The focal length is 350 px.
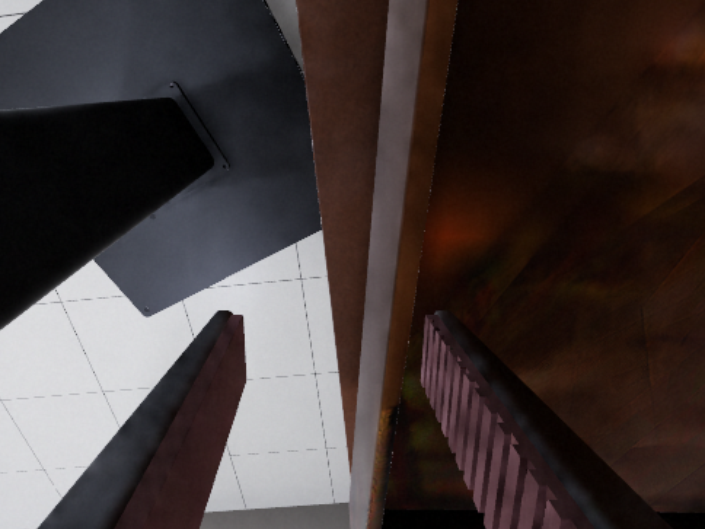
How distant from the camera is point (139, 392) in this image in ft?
4.23

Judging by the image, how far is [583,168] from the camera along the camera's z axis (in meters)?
0.20

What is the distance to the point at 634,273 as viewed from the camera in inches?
9.44

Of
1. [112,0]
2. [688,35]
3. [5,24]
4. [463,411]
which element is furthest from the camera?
[5,24]

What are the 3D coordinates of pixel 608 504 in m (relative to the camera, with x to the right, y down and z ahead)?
(0.028, 0.027, 0.046)

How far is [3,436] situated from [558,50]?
2.06m

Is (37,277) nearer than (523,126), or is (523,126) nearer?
(523,126)

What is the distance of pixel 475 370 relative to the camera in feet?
0.23

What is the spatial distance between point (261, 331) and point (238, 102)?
32.19 inches

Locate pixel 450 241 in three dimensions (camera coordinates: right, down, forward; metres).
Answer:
(0.058, -0.016, 0.217)

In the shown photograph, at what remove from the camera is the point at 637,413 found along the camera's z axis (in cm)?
30.2

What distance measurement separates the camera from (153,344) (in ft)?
3.91

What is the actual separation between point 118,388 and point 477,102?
5.048 ft

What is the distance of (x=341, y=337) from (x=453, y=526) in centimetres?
19.1

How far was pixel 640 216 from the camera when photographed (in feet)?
0.72

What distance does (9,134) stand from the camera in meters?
0.24

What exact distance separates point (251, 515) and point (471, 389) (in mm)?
1968

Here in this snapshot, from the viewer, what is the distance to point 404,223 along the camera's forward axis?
0.14 m

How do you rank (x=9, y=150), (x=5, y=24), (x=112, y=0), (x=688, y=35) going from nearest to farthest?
1. (x=688, y=35)
2. (x=9, y=150)
3. (x=112, y=0)
4. (x=5, y=24)

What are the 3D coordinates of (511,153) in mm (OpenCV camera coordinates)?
(86, -62, 195)

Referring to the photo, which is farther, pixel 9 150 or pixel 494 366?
pixel 9 150

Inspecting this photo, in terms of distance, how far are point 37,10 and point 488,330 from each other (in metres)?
0.79
